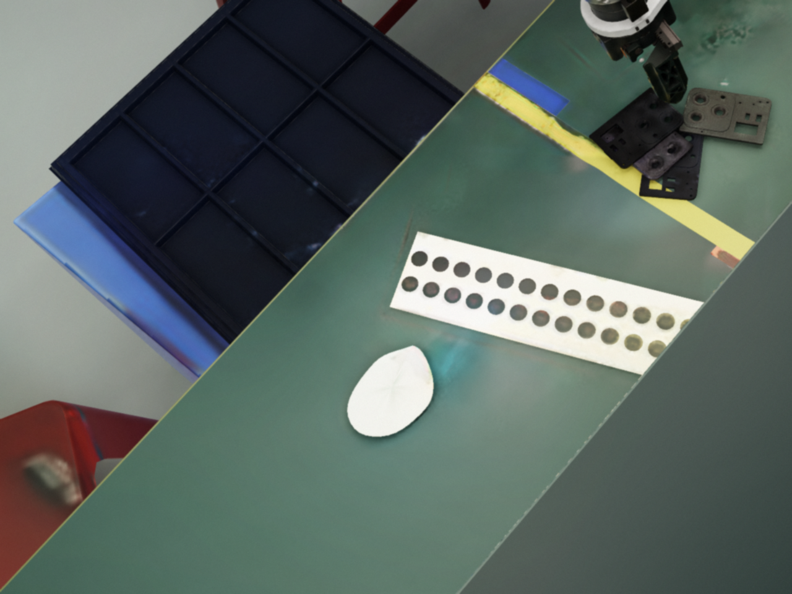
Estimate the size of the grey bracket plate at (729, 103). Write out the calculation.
True size ~ 7.5 cm
Opposite edges: (684, 108), (767, 122)
Size in pixels = sqrt((767 - 684)**2 + (122 - 108)**2) = 84 px
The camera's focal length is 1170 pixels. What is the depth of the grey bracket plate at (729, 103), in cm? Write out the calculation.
Depth = focal length * true size / size in pixels = 1170 * 7.5 / 84 = 104.5 cm
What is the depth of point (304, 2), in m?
1.474
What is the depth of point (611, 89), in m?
1.107
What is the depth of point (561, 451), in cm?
98.2
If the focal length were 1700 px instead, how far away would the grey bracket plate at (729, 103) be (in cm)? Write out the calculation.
Depth = focal length * true size / size in pixels = 1700 * 7.5 / 84 = 151.8 cm
